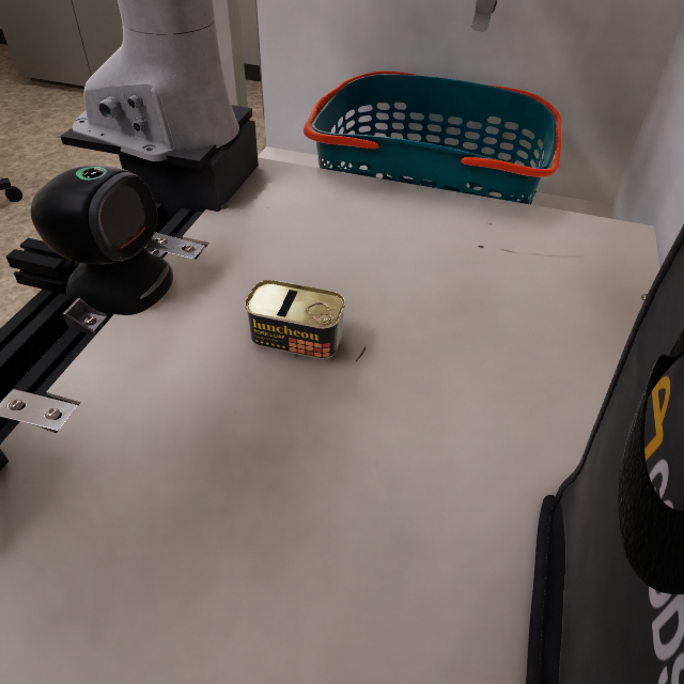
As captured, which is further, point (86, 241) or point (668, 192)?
point (668, 192)

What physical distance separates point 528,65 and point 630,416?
85.3 centimetres

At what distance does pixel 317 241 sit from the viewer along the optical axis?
0.769 m

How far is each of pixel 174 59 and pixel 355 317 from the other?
0.378 meters

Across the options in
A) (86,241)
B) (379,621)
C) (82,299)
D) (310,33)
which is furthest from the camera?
(310,33)

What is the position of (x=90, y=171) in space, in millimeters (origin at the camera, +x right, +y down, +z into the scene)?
(-252, -171, 591)

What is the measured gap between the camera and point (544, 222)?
0.814 m

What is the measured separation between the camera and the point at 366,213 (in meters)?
0.819

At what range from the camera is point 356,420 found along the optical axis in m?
0.561

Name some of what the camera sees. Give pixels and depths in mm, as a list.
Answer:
- teal basket [453, 172]: 846 mm
- tin [275, 317]: 586 mm

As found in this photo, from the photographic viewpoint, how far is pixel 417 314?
2.202ft

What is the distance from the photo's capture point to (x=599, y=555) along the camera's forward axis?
0.354 metres

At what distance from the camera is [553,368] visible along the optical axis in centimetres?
61.7

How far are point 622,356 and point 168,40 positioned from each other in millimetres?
609

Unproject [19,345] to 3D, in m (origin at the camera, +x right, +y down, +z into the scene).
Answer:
(-0.343, 0.004, 0.627)

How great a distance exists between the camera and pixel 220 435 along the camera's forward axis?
54.5cm

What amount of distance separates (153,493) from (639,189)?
861 millimetres

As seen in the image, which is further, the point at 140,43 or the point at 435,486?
the point at 140,43
